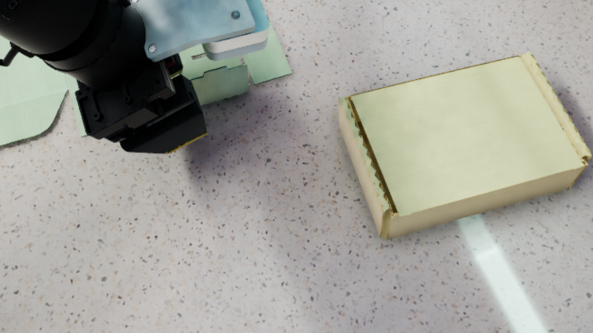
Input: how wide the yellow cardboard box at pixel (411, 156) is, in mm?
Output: Looks like 108 mm.
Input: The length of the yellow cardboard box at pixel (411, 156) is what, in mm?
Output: 161 mm, roughly.
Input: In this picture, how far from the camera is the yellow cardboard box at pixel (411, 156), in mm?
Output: The depth is 464 mm.
